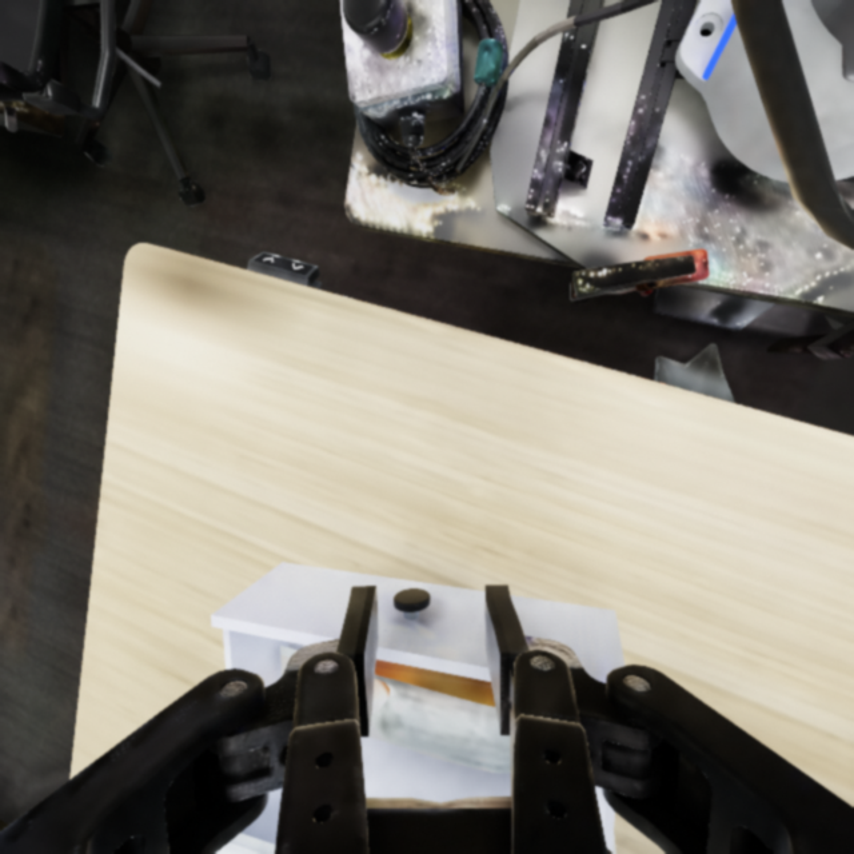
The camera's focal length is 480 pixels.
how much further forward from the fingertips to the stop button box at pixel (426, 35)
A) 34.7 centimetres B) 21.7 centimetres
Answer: B
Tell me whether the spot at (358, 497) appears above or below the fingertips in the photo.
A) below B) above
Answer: B
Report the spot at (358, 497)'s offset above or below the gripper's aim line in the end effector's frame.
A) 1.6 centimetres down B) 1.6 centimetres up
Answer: A
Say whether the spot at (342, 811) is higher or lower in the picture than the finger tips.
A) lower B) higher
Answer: A
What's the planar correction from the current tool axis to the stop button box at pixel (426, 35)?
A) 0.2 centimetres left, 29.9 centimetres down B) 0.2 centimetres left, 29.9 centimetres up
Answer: B
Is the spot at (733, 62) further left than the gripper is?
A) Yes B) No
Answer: B
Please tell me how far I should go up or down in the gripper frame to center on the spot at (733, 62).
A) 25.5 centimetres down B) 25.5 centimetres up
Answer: B
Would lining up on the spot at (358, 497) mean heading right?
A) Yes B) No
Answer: B
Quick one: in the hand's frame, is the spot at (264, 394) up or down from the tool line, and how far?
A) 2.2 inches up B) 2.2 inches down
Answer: A
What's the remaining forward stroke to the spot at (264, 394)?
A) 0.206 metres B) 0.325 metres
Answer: A
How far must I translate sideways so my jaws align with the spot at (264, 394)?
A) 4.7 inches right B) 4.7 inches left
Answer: B
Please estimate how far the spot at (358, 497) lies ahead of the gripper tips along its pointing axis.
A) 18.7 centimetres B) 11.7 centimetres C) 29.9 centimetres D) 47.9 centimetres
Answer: A
